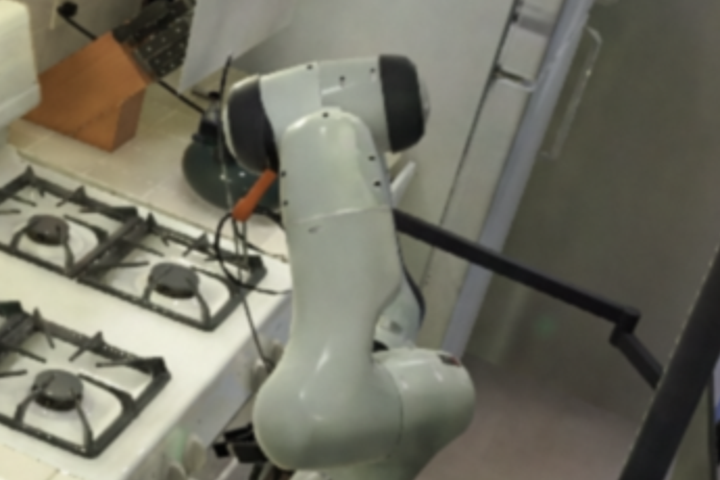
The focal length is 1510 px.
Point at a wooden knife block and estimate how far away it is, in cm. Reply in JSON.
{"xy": [99, 90], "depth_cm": 260.9}
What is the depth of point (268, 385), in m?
1.472
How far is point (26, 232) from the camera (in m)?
2.340
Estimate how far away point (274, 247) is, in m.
2.535
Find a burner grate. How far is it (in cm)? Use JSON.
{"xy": [99, 268], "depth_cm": 229.8}
